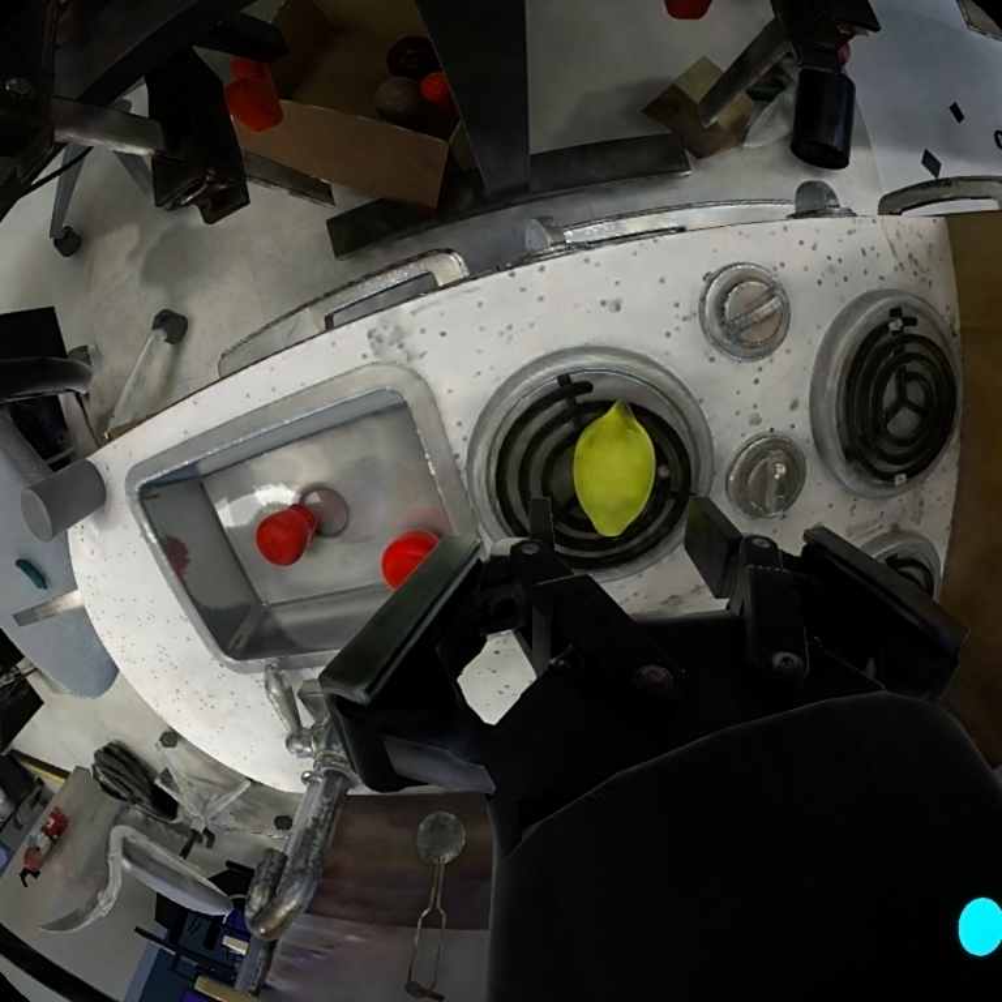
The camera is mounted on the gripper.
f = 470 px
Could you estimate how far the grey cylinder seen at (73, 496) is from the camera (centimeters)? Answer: 24.1
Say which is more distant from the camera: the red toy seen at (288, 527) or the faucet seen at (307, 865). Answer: red toy
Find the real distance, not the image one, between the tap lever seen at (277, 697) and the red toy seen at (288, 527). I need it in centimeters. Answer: 12.2
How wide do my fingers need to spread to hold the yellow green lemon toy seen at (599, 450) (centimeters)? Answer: 4.1
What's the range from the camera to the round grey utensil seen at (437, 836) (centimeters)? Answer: 27.8
